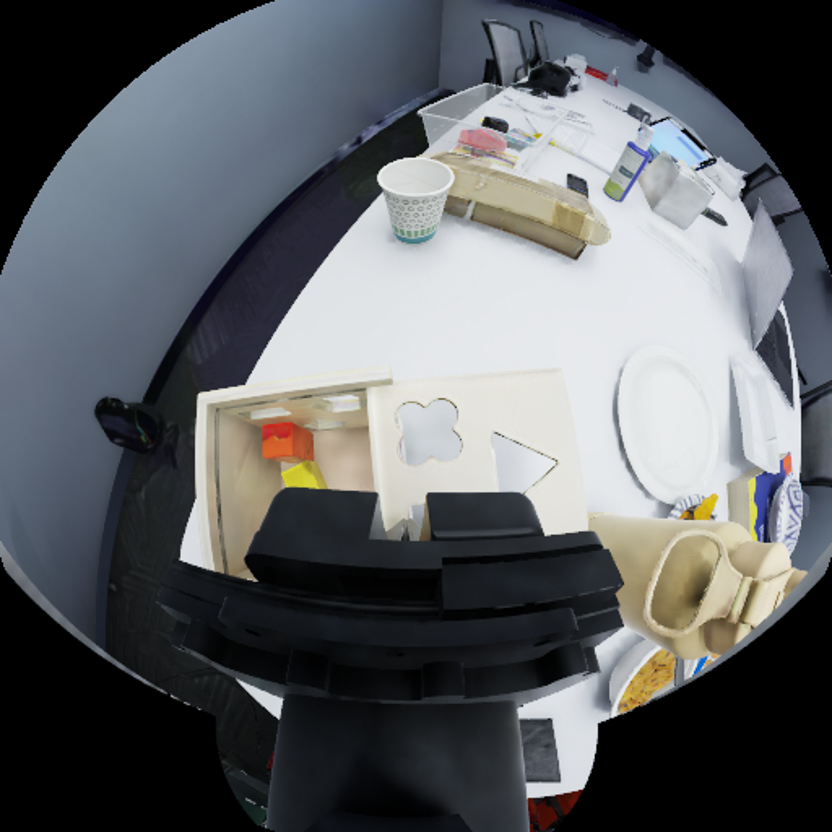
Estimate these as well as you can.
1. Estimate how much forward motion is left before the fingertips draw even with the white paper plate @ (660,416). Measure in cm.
16.2 centimeters
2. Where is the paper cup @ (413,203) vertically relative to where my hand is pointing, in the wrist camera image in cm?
19.3 centimeters up
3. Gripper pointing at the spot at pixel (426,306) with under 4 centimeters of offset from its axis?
No
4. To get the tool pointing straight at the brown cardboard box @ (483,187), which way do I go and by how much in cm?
9.3 centimeters right and 23.1 centimeters up
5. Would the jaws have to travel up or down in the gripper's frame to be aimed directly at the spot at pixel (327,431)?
Down
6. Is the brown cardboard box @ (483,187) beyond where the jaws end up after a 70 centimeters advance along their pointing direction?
No
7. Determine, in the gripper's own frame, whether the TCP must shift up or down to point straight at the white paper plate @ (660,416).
Down
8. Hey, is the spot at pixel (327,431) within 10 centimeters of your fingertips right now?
No
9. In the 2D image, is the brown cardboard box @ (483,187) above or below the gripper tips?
Above
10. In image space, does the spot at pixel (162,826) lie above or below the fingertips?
Below
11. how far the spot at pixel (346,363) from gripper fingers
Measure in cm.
21.9 centimeters
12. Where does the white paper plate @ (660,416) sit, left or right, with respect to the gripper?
Right
